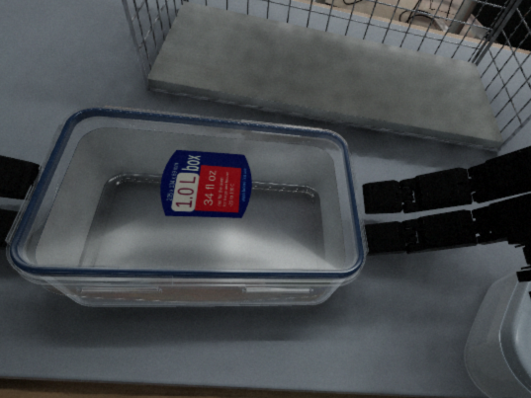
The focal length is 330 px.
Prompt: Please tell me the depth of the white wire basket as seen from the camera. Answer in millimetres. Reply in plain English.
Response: Maybe 372 millimetres.

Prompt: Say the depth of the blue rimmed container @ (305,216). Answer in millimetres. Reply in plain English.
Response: The camera is 206 millimetres from the blue rimmed container @ (305,216).

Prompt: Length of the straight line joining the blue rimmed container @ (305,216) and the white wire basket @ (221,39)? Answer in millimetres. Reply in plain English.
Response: Close to 279 millimetres.

